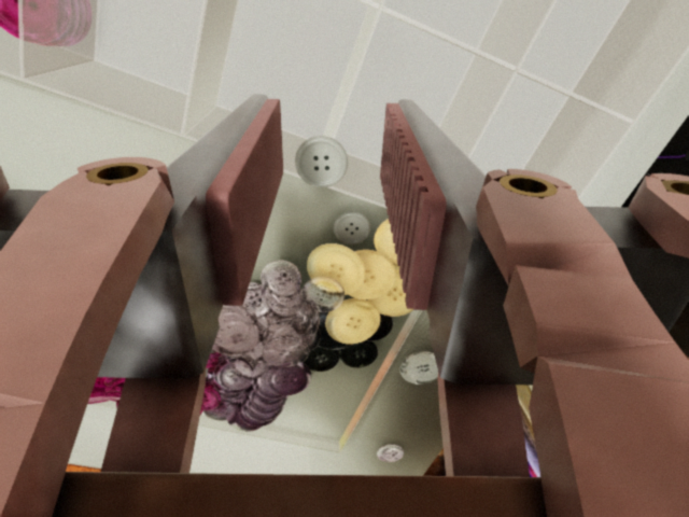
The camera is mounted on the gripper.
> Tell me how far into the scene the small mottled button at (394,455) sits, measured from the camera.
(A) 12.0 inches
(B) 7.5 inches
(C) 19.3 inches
(A)
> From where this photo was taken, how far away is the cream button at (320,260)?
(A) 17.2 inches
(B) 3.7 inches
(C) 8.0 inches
(C)
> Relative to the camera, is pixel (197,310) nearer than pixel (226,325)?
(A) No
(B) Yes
(B)
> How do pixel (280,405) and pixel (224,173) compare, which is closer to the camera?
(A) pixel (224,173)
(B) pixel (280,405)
(A)
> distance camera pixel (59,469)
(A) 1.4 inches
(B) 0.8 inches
(B)
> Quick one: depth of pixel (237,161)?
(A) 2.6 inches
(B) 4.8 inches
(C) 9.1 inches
(A)
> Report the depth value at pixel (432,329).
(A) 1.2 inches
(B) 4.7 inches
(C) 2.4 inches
(C)
